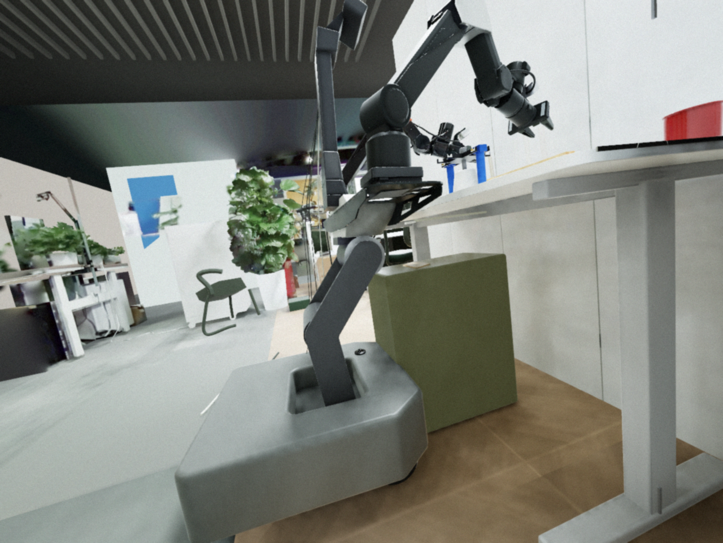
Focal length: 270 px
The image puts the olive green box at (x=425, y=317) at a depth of 88.8 cm.
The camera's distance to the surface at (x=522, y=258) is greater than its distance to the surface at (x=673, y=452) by 60.0 cm.
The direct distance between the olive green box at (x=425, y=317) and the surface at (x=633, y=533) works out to 61.4 cm.
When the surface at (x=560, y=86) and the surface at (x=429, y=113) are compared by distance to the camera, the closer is the surface at (x=560, y=86).
